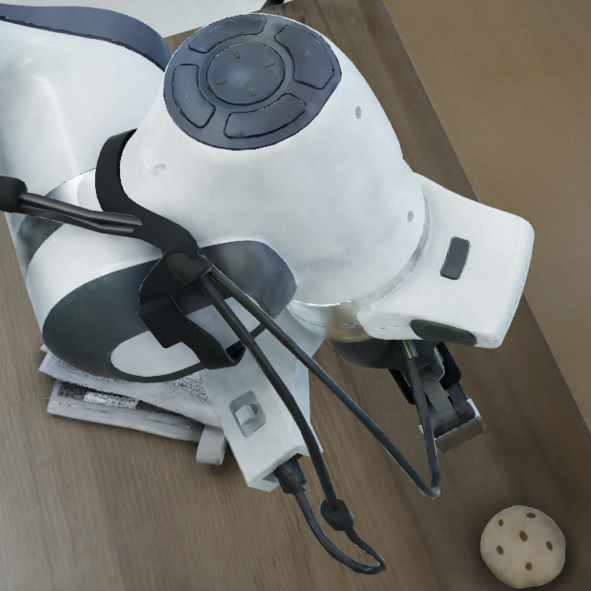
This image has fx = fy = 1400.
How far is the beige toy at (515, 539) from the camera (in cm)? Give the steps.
Actual size ≈ 5.4 cm
Edge pixels: (493, 517), (553, 577)
Size in the image = √((553 − 493)² + (577 − 517)²) = 85 px
Depth = focal length × actual size / size in the image = 1400 × 5.4 / 85 = 88.9 cm
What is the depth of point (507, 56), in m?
0.964
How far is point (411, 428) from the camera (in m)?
0.957
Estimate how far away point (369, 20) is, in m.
1.165
